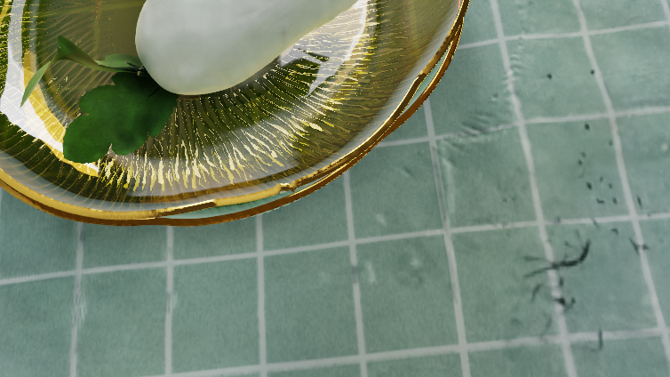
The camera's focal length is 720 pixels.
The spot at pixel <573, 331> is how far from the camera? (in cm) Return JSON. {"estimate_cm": 27.7}
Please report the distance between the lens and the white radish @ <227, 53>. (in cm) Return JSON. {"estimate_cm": 28.4}
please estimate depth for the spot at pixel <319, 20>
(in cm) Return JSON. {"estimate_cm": 30.3}
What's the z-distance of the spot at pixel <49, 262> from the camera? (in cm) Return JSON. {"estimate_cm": 30.9}
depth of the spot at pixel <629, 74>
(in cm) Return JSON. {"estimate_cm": 32.3}
